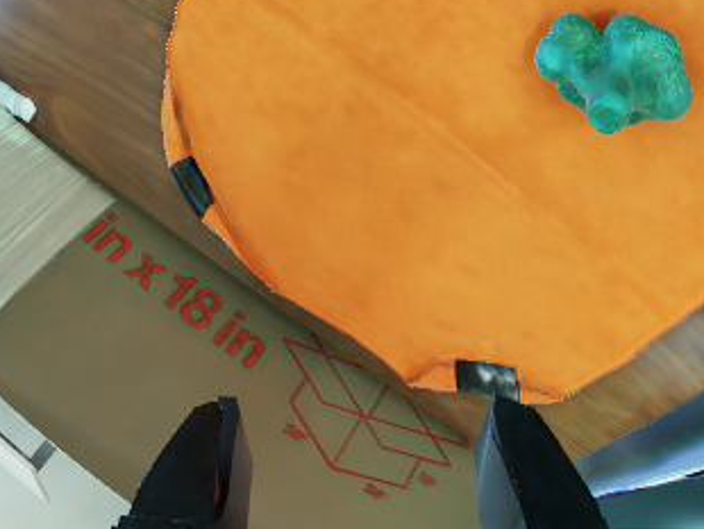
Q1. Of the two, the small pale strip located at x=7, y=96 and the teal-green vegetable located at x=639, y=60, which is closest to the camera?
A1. teal-green vegetable

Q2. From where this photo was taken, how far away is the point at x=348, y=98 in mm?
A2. 254

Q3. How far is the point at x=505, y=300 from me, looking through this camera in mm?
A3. 288

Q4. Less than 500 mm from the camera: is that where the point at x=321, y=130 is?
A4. yes

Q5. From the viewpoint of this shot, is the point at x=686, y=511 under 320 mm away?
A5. no

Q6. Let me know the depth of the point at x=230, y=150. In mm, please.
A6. 306

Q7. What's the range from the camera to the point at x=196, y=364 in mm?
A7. 344

